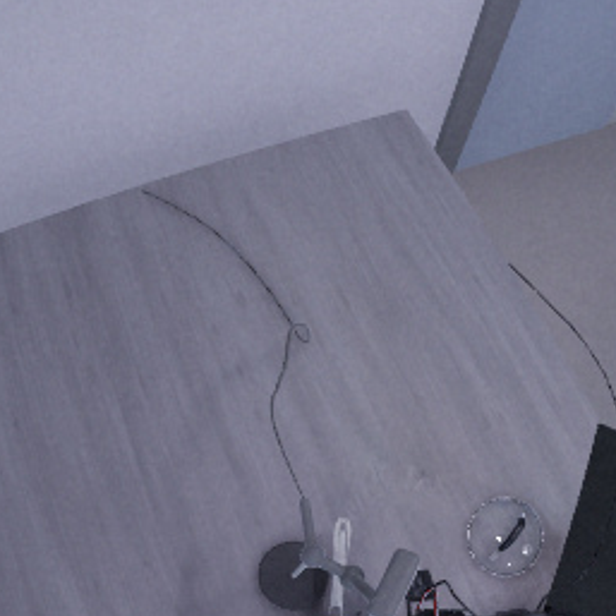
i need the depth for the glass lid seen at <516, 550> 107 cm.
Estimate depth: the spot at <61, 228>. 131 cm.
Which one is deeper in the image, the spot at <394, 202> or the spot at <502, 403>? The spot at <394, 202>.
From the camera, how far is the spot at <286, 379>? 121 cm.
